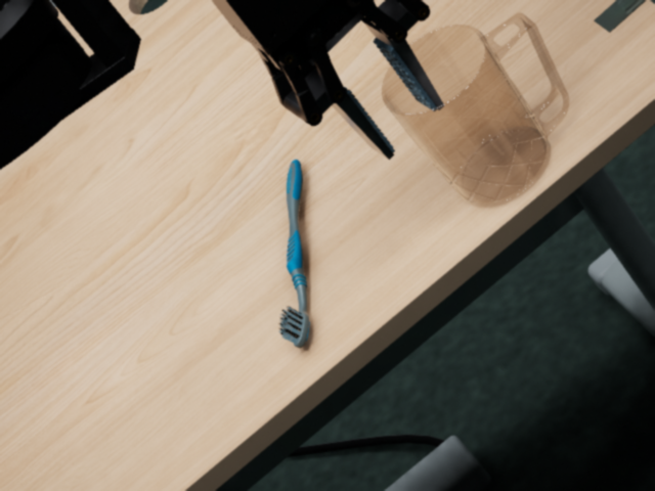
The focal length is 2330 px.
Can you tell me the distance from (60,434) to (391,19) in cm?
39.6

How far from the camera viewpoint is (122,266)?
1.705 meters

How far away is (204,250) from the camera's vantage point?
1666 millimetres

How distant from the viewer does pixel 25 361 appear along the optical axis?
1.693 metres

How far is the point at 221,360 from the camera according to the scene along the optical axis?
1.579 m

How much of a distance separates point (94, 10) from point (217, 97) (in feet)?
2.581

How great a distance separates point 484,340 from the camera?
2.408 meters

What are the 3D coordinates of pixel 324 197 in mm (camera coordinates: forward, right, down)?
(1632, -2, -33)

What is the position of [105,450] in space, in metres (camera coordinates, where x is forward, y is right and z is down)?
(1.582, -0.151, 0.139)

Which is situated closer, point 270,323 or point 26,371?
point 270,323

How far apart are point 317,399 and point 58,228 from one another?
34.1cm

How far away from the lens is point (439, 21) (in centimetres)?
169.2

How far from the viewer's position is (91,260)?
1.729 meters

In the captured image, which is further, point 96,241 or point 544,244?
point 544,244

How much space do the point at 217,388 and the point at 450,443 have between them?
29.72 inches

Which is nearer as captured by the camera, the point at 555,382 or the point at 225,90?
the point at 225,90

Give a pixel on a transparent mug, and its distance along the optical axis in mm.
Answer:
[461,65], 1536 mm

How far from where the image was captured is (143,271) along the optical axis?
1687 millimetres
